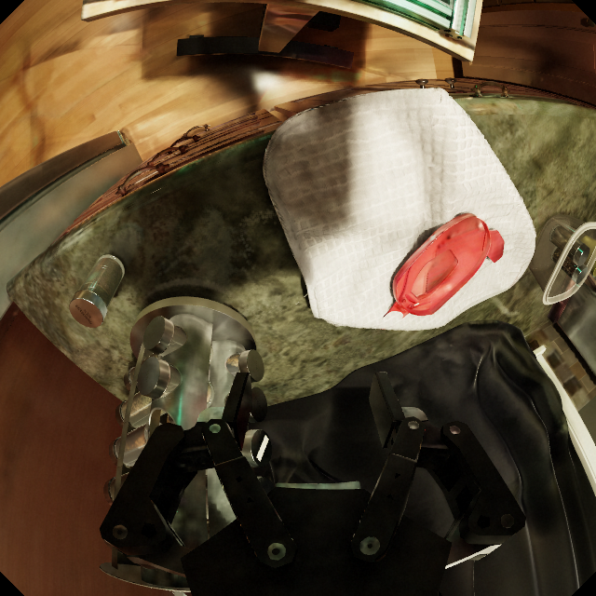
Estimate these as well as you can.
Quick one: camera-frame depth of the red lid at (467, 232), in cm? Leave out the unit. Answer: 32.9
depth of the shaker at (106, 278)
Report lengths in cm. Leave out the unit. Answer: 26.2
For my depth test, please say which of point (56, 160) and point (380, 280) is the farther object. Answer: point (56, 160)
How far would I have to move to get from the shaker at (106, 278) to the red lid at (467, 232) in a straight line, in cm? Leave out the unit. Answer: 46.0
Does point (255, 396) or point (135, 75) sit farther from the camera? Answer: point (135, 75)
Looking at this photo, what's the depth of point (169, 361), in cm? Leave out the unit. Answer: 28.1
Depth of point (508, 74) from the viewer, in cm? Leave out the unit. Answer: 55.6
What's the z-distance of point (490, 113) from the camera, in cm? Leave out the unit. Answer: 23.6
